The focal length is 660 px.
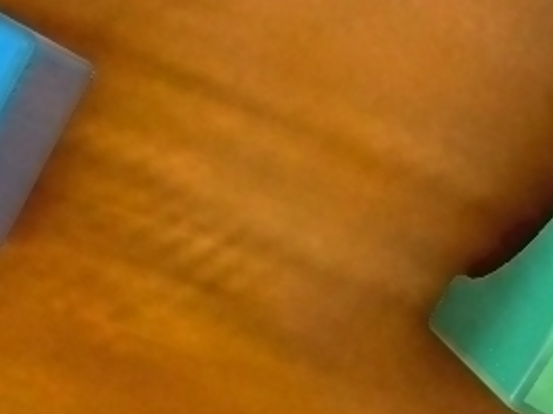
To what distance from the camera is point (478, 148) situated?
89 millimetres

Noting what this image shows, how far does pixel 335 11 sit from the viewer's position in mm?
86

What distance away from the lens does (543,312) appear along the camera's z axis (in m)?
0.064

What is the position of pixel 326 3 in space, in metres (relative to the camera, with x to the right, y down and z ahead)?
(0.007, -0.027, 0.086)

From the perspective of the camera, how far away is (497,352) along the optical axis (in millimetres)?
68

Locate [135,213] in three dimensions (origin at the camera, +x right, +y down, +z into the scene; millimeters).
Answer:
(-19, 1, 87)

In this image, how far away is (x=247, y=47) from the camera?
0.086 metres

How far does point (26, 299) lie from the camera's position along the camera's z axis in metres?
0.087

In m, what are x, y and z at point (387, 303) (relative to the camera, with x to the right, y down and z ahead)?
(0.016, 0.013, 0.091)

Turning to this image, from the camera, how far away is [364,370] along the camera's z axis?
9.2 centimetres

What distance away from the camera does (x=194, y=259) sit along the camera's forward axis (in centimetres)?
8.8

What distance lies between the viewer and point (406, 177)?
0.089m
